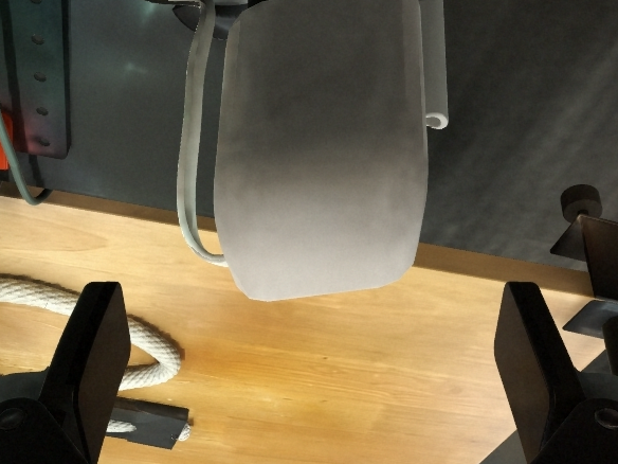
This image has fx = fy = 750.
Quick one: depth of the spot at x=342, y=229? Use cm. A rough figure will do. 18 centimetres
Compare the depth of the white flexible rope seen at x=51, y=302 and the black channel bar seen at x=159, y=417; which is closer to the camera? the white flexible rope
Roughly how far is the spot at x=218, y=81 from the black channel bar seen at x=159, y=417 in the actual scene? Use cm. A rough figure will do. 45 centimetres
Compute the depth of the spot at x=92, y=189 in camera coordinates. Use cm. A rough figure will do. 49 centimetres
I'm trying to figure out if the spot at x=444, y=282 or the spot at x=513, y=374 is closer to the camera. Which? the spot at x=513, y=374
